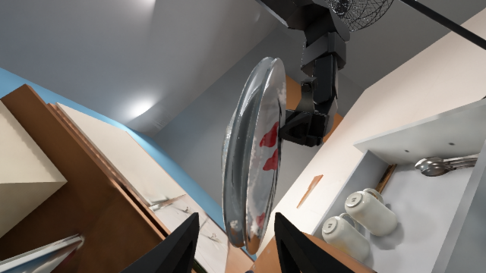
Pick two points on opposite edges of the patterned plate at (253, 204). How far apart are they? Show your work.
Real size ≈ 14.1 cm
Edge pixels: (244, 245), (270, 63)
Size in the image = √((270 − 244)² + (245 − 63)²) = 184 px
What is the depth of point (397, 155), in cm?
49.8
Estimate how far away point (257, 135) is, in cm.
22.6
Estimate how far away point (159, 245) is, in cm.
6.2
